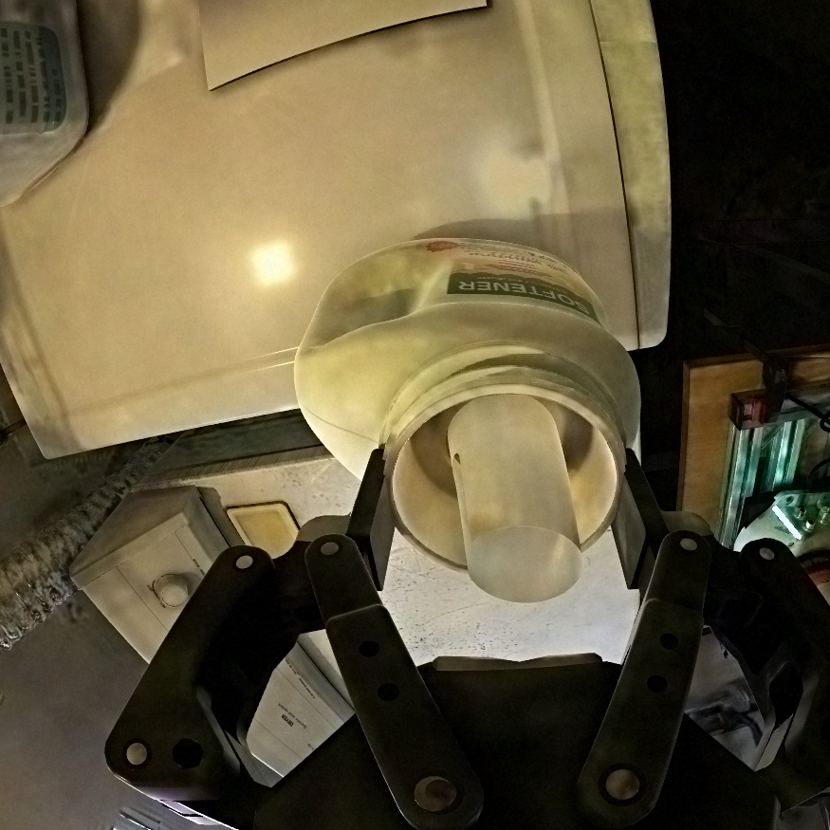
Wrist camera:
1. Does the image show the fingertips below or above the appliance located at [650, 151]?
below
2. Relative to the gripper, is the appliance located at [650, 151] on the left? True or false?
false
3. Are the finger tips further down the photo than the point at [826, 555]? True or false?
false
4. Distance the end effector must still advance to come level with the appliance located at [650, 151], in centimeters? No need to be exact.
about 20 cm
